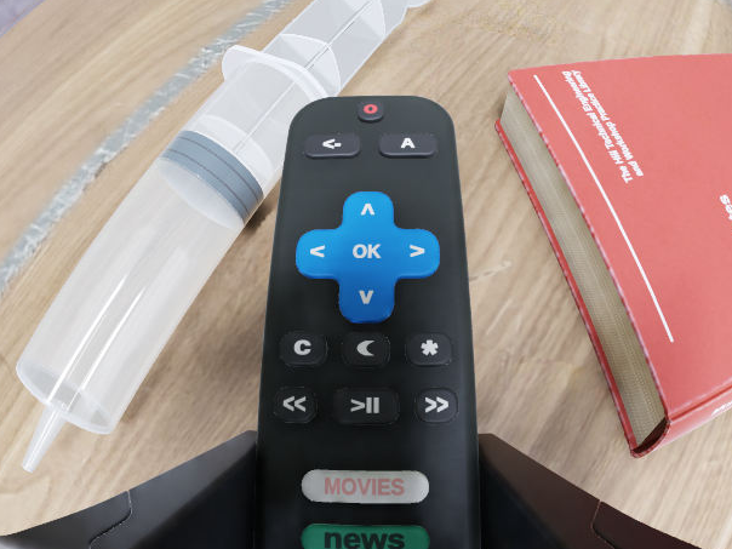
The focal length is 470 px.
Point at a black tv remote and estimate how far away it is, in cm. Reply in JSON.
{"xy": [333, 489], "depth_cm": 7.2}
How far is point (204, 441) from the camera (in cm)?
16.3
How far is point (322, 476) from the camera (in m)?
0.073
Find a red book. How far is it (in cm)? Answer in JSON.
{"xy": [673, 325], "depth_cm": 14.5}
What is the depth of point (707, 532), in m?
0.141
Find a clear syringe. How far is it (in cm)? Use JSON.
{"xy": [198, 202], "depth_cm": 16.0}
